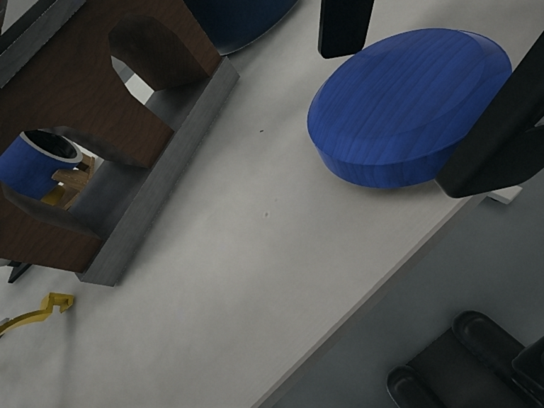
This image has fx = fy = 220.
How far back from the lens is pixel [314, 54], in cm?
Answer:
17.6
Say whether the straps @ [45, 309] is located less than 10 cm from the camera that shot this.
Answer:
no
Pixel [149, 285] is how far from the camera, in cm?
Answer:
14.7
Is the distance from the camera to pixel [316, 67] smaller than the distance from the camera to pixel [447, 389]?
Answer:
yes
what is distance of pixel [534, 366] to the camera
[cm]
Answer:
27.5
